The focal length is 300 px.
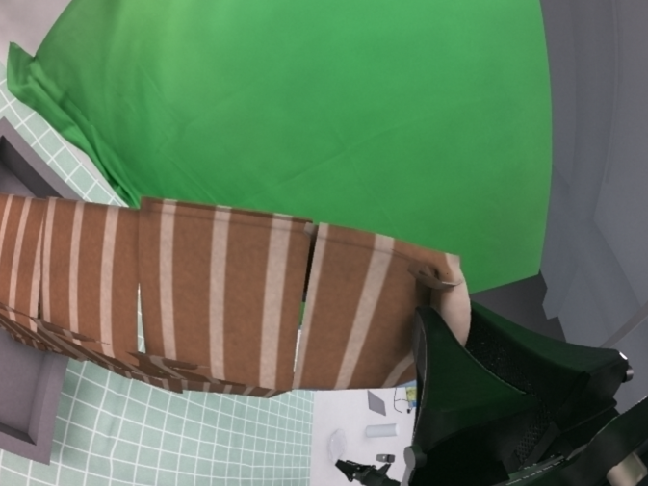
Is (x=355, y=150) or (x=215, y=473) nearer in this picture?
(x=355, y=150)

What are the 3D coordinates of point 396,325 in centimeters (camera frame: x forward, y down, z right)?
(12.6, 3.7, 3.2)

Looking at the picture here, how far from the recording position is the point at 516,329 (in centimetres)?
8.0

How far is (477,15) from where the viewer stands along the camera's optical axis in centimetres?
26.6

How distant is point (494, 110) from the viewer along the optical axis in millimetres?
368

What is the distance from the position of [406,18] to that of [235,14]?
21.5cm

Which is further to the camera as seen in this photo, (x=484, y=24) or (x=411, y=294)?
(x=484, y=24)

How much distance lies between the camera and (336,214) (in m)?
0.556

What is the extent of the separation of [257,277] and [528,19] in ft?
1.472

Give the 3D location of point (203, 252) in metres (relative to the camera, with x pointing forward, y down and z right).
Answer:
(0.123, 0.004, -0.053)

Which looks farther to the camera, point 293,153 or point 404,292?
point 293,153

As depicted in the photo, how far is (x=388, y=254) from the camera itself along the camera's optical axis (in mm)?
116

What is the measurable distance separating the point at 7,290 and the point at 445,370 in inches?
9.69

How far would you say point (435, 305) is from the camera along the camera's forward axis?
0.107 metres

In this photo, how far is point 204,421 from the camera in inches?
20.62

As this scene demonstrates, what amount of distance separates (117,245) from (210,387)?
24.7 cm

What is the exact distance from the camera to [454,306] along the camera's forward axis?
3.88 inches
